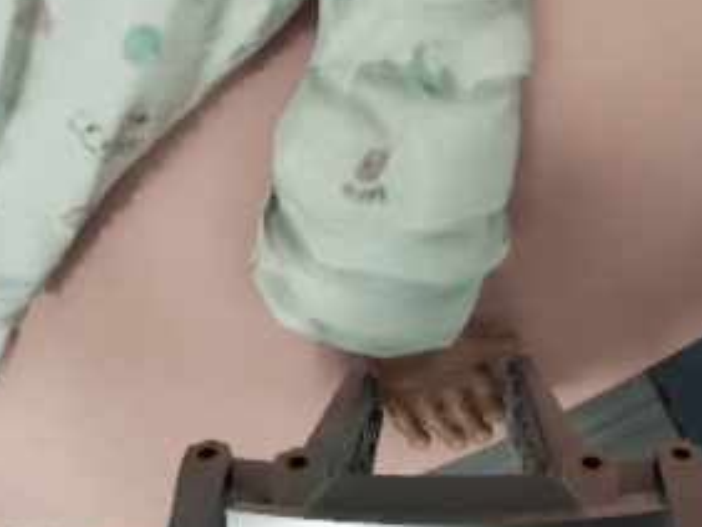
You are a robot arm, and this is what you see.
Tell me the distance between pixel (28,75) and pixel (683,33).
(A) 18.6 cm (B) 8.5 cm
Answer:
A
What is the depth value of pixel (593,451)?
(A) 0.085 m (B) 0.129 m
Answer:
A
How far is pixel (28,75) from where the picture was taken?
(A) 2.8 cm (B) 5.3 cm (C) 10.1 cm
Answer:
C
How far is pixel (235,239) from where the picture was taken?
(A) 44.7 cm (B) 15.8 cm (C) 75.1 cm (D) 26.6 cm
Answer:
B
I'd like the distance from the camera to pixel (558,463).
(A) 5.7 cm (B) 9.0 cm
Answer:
B
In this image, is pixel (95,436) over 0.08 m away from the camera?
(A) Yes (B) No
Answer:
A
